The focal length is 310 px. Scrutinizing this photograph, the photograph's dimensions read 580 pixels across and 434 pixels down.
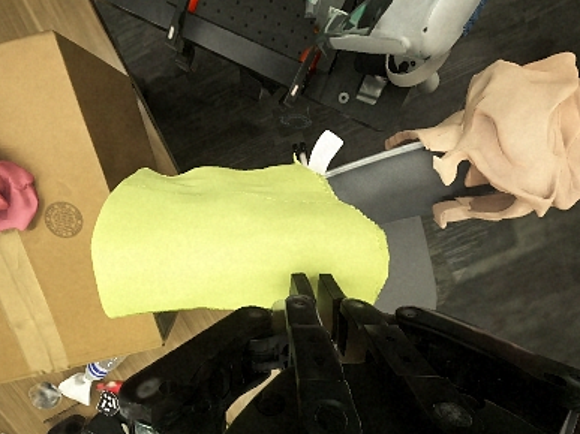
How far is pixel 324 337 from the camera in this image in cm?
9.1

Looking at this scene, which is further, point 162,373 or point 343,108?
point 343,108

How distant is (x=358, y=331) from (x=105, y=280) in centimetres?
12.3

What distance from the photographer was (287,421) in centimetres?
7.1

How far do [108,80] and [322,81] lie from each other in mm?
372

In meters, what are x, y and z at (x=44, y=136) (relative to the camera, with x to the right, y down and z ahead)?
(-0.328, -0.105, 0.392)

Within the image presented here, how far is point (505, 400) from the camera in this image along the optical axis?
0.088 metres

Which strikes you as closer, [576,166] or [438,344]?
[438,344]

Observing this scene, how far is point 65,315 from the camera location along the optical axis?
439mm

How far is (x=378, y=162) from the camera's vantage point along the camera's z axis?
0.382 m

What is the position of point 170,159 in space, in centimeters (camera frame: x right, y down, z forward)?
(-26.4, -12.2, 66.5)

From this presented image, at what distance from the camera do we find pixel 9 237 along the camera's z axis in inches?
16.07

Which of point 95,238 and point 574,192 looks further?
point 574,192

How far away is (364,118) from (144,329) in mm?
540

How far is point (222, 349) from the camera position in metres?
0.093

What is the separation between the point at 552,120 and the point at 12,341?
2.427ft

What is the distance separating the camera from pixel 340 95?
1.998 ft
